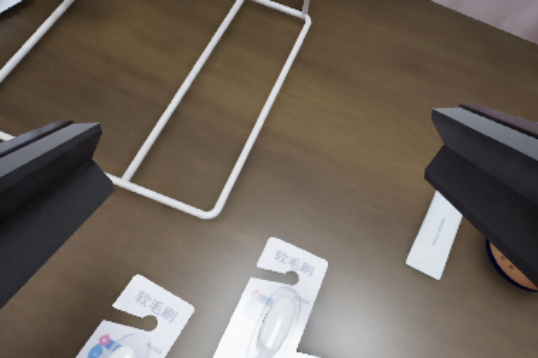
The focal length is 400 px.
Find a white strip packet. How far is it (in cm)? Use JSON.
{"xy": [435, 253], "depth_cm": 26.3}
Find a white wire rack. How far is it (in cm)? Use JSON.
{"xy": [127, 178], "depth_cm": 26.1}
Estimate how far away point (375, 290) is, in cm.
25.1
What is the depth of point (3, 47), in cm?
30.1
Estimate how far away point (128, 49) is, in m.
0.313
